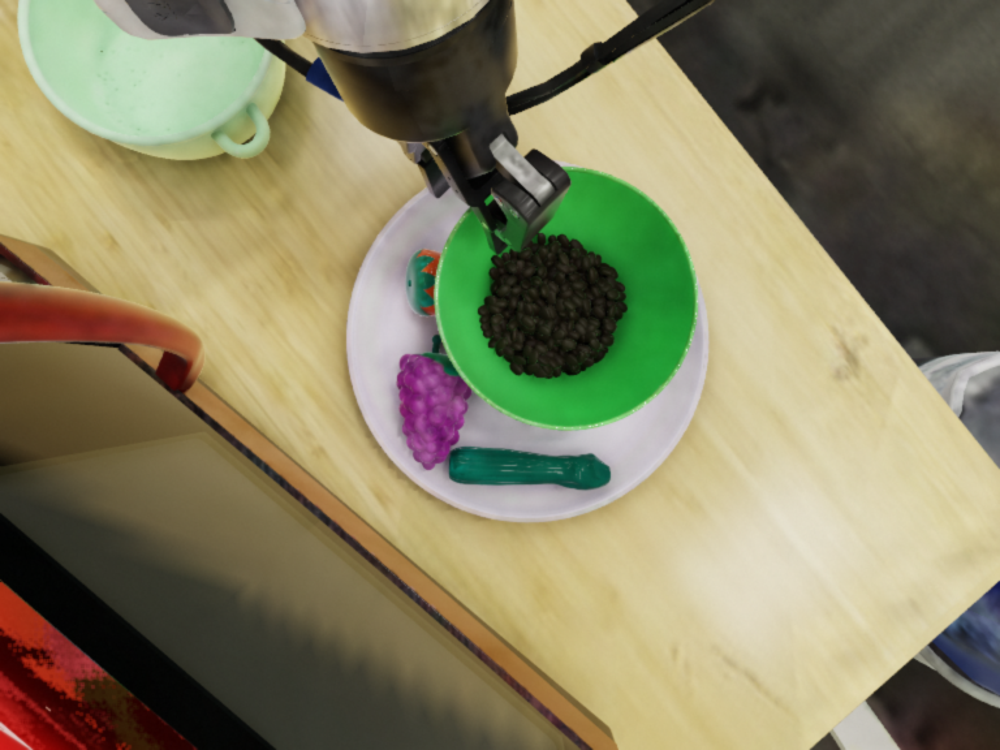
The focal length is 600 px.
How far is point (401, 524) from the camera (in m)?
0.42
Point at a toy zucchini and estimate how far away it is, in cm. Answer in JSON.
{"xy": [583, 478], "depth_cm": 39.7}
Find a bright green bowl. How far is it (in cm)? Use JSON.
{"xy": [637, 235], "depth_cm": 38.5}
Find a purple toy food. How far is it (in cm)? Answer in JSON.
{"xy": [429, 380], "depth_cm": 37.0}
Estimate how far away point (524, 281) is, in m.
0.40
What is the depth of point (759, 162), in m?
1.29
